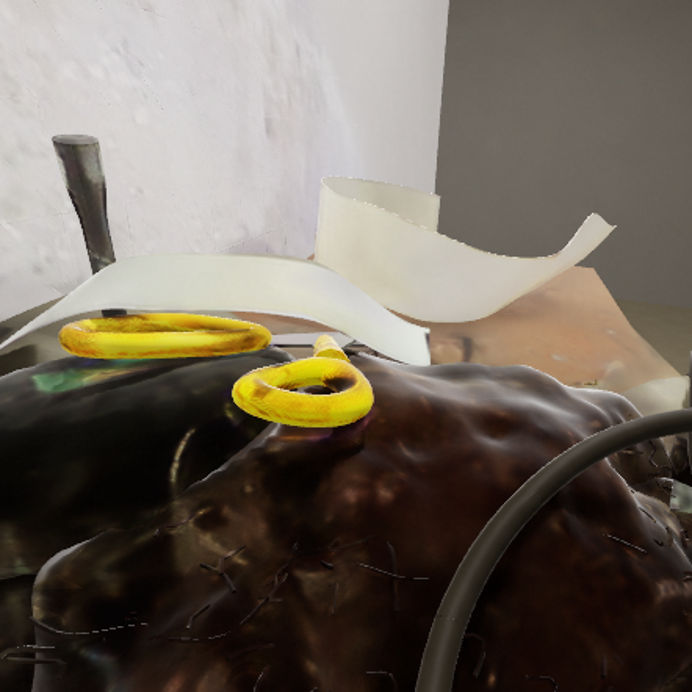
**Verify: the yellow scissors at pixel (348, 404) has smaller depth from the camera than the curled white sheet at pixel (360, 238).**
Yes

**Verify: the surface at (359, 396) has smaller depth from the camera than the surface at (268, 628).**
No

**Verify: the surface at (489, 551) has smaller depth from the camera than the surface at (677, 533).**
Yes

